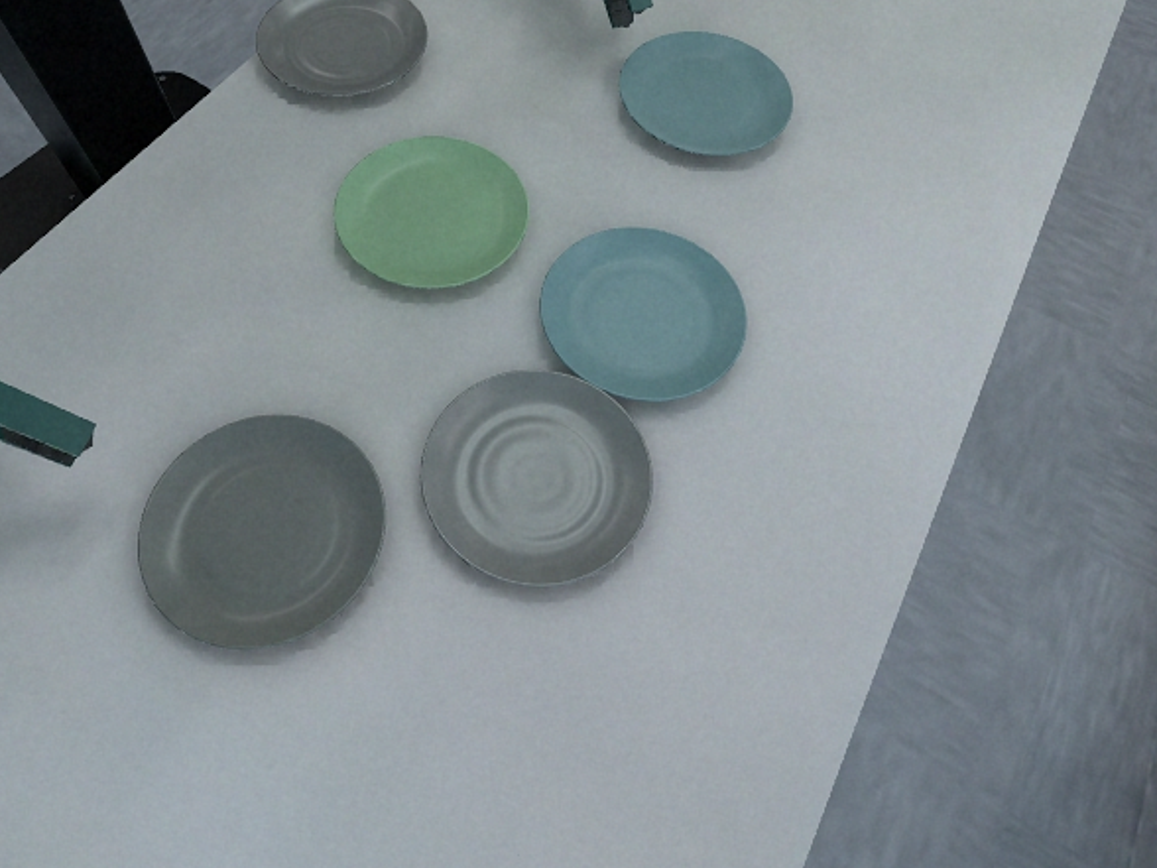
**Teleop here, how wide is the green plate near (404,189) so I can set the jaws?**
around 182mm

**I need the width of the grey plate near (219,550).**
around 183mm

